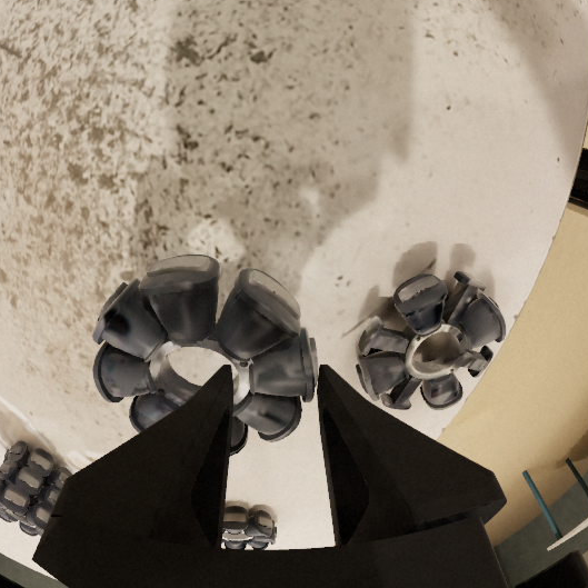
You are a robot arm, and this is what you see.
Which is nearer to the camera, would you say: the spot at (258, 367) or the spot at (341, 408)?
Looking at the spot at (258, 367) and the spot at (341, 408), the camera sits closer to the spot at (341, 408).

Seen from the camera, which is farther off, the spot at (130, 296) or the black roller assembly @ (39, 516)?
For the spot at (130, 296) versus the black roller assembly @ (39, 516), the deeper object is the black roller assembly @ (39, 516).

What's the z-distance of the spot at (118, 389) from the camera?
The spot at (118, 389) sits 0.109 m from the camera.

Determine whether the spot at (185, 461) or the spot at (82, 571) is closer to the camera.
Between the spot at (185, 461) and the spot at (82, 571), the one more in the foreground is the spot at (82, 571).

